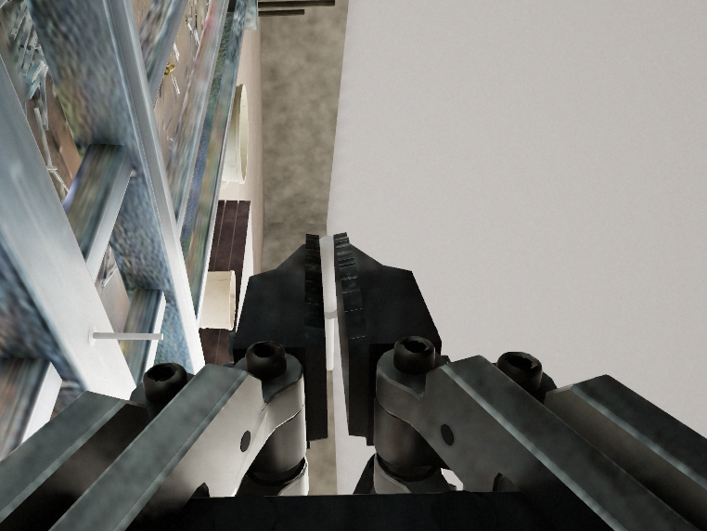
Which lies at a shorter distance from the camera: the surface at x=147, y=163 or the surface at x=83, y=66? The surface at x=83, y=66
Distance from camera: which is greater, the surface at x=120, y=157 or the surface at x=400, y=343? The surface at x=120, y=157
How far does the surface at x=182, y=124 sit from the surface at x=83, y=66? Roughly 275mm
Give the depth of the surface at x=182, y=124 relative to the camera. Roughly 528mm
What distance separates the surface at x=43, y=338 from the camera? Roughly 189mm
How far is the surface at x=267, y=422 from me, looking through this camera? Roughly 66mm
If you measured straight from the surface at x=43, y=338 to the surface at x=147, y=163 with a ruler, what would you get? Roughly 147mm
